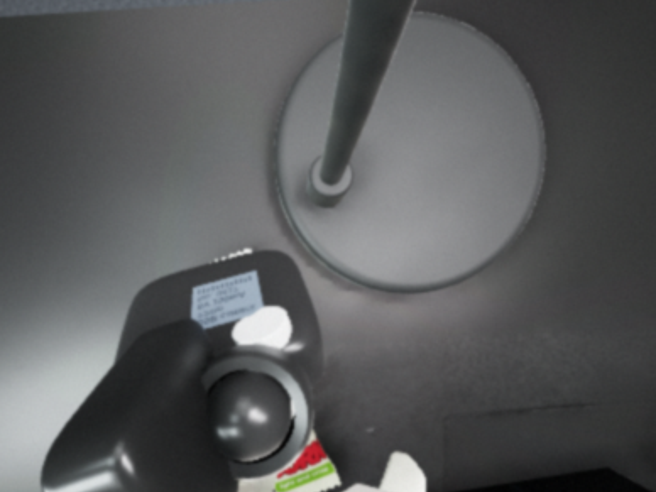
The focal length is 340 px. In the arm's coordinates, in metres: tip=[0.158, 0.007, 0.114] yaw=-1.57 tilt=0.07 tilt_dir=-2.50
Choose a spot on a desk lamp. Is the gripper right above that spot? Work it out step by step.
Desk lamp: pixel (391, 100)
Where the gripper would land: (306, 416)
Gap right in the picture ≈ 0.047 m
Gap up in the picture ≈ 0.185 m
Picture right, in the arm's axes = (cos(yaw), sin(yaw)) = (cos(-1.57), sin(-1.57)) = (0.001, -1.000)
Picture up, in the arm's axes = (-sin(yaw), cos(yaw)) = (1.000, 0.001)
Move = gap right × picture right + gap up × picture up = 0.047 × (0.001, -1.000) + 0.185 × (1.000, 0.001) = (0.185, -0.047) m
New position = tip + move = (0.158, 0.007) + (0.185, -0.047) = (0.343, -0.040) m
Distance to move = √(0.185² + (-0.047)²) = 0.191 m
Lined up (within 0.02 m)? 0.191 ≥ 0.02, so no
